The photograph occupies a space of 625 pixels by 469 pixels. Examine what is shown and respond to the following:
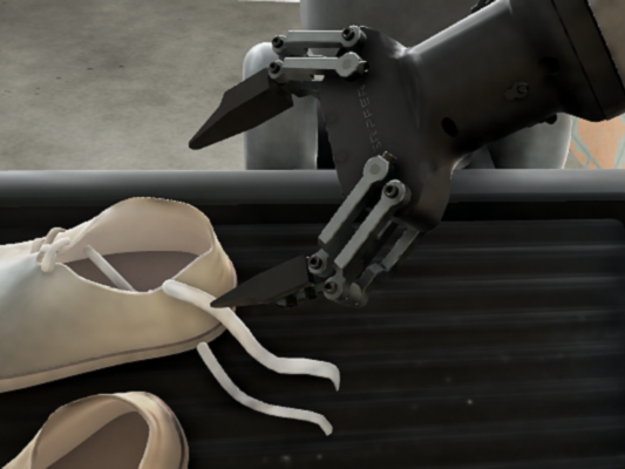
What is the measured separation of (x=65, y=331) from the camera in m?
0.338

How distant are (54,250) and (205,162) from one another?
1756mm

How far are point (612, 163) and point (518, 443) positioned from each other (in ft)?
6.069

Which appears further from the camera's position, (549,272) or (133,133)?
(133,133)

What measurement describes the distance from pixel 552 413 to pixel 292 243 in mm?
191

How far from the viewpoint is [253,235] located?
41.7 cm

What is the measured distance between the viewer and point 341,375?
384mm

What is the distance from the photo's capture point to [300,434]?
370mm

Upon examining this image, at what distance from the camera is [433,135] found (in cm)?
24.7

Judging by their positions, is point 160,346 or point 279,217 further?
point 279,217

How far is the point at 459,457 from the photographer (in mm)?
372

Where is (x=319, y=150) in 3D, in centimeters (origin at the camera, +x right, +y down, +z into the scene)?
(0.6, -7.2, 55.4)

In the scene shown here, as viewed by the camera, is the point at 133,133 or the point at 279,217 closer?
the point at 279,217

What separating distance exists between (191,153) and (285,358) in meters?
1.775

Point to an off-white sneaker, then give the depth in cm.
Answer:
(33, 337), 33.4 cm

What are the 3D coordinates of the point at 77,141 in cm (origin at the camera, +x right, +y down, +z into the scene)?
(-75.2, -29.9, 210.5)

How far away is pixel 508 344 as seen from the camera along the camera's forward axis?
40.4 cm

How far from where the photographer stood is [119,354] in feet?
1.196
